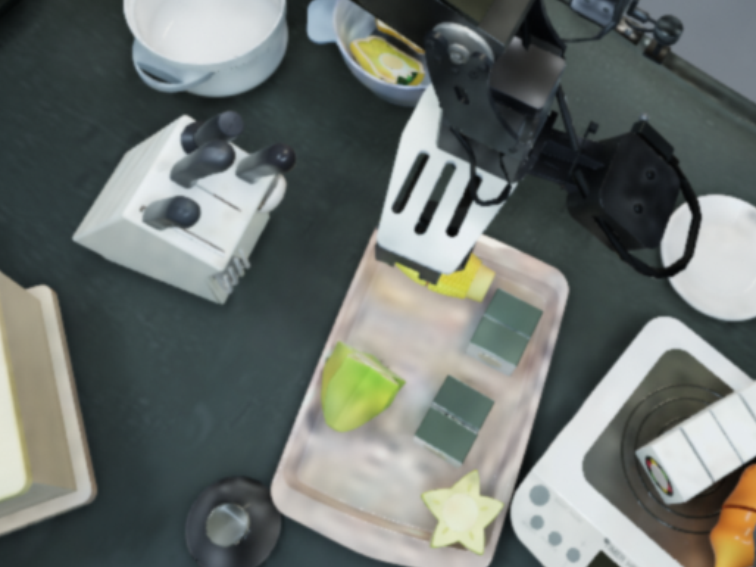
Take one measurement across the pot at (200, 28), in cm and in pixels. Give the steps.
Real span ≈ 11.5 cm
Opposite edges: (128, 23), (286, 10)
Span in pixels = √((286 − 128)² + (23 − 10)²) = 159 px
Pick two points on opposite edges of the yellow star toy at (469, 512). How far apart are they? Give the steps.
Real span ≈ 4.1 cm
Opposite edges: (436, 518), (501, 508)
Span in pixels = √((501 − 436)² + (518 − 508)²) = 66 px
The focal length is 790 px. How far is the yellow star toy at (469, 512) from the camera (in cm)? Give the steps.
Distance from the camera = focal length × real span / span in pixels = 790 × 4.1 / 66 = 49.1 cm
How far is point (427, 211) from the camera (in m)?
0.408
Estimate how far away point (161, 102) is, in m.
0.614
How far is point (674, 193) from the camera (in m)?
0.406
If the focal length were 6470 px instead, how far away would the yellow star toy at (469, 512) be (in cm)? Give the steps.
Distance from the camera = focal length × real span / span in pixels = 6470 × 4.1 / 66 = 401.9 cm
